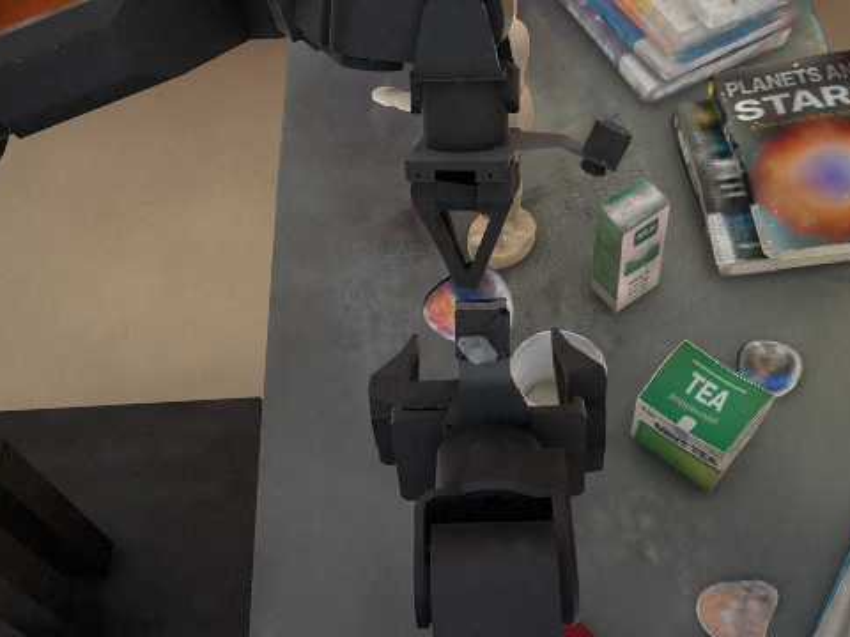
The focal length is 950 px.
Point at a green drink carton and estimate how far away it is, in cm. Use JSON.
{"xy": [634, 227], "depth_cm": 80.1}
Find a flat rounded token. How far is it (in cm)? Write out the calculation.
Location: (728, 611)
Edge pixels: (698, 607), (775, 607)
Span in pixels = 775 − 698 = 77 px
True span ≈ 5.8 cm
Depth = focal length × true span ÷ span in pixels = 950 × 5.8 ÷ 77 = 71.6 cm
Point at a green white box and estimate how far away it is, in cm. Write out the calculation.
Location: (698, 406)
Edge pixels: (651, 378), (743, 445)
Span in pixels = √((743 − 651)² + (445 − 378)²) = 114 px
True span ≈ 8.8 cm
Depth = focal length × true span ÷ span in pixels = 950 × 8.8 ÷ 114 = 73.3 cm
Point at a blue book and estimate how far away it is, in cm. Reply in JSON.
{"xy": [634, 34], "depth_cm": 104.7}
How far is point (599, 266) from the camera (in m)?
0.875
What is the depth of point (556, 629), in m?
0.415
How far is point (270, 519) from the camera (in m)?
0.833
